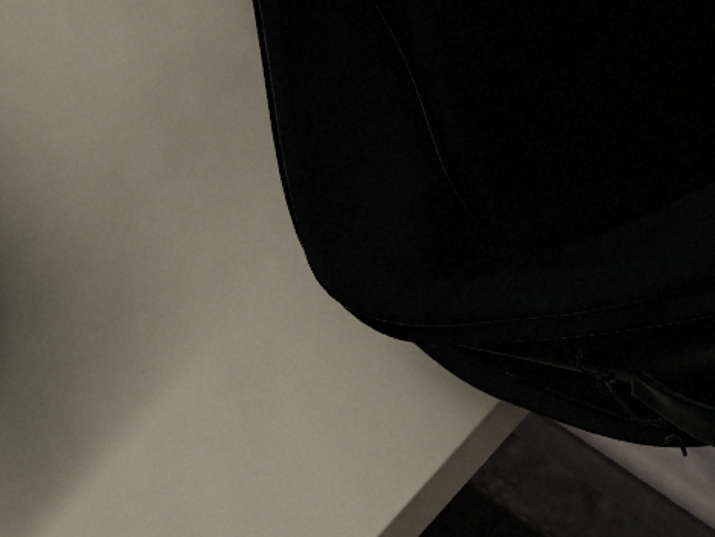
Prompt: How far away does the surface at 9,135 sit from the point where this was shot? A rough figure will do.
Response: 4 feet.

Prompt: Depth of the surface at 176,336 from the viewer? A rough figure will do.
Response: 4 feet.

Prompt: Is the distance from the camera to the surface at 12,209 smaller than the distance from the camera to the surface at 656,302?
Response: No.

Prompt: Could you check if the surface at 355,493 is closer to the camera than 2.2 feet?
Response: No.

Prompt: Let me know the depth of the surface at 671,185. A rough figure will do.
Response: 4 feet.

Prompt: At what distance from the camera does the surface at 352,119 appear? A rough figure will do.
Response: 4 feet.

